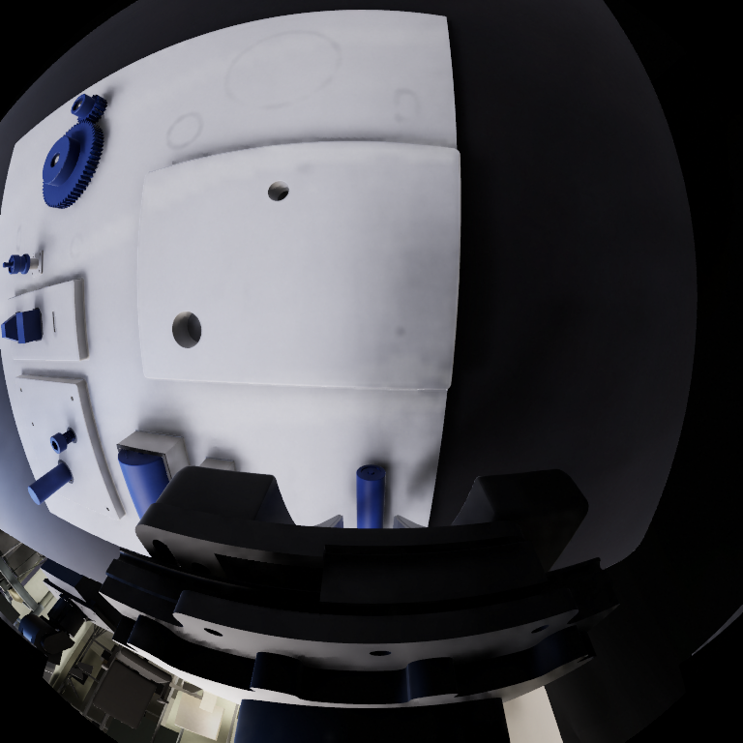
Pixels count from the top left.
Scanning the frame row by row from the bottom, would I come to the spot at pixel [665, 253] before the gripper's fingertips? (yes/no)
no
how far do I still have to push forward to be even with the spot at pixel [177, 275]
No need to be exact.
2cm
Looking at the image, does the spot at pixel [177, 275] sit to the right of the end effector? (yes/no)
no
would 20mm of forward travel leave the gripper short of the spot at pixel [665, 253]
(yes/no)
yes
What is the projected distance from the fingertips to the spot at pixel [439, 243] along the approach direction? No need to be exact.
2cm
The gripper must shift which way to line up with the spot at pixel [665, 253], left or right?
right
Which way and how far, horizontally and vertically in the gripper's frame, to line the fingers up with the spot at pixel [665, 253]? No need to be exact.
right: 20cm, up: 15cm
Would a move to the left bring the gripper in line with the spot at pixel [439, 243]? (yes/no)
no
